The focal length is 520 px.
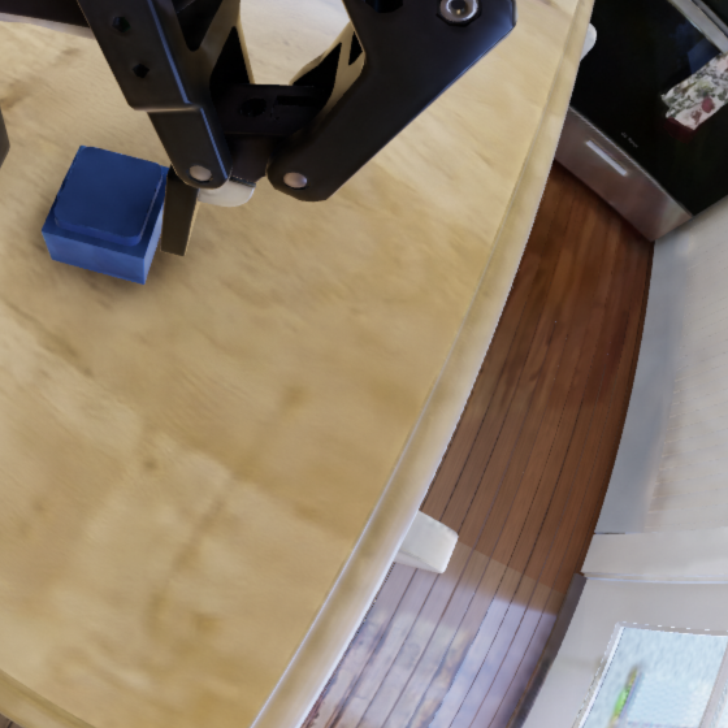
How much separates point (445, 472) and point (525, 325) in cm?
48.5

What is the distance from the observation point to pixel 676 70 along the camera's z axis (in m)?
1.122

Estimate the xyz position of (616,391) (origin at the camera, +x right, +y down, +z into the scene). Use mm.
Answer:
(779, 103, 1486)

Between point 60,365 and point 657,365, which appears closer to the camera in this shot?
point 60,365

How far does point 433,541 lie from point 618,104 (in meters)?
1.561

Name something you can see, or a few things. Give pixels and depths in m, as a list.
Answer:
- blue building block (113, 187): 0.128 m

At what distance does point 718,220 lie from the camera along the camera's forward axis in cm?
146.7

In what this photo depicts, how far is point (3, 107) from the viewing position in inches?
5.54

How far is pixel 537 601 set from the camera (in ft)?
3.965

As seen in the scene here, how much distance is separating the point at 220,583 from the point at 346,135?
4.79 inches

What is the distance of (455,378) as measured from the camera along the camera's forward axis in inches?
7.31

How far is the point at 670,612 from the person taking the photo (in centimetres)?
95.4

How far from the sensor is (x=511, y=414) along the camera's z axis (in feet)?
4.296

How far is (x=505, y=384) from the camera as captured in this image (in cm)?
132.4

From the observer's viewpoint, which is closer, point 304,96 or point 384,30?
point 384,30

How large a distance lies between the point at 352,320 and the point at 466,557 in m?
1.127

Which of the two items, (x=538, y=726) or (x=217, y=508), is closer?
(x=217, y=508)

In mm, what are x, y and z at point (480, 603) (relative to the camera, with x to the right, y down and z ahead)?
(282, 579, 1149)
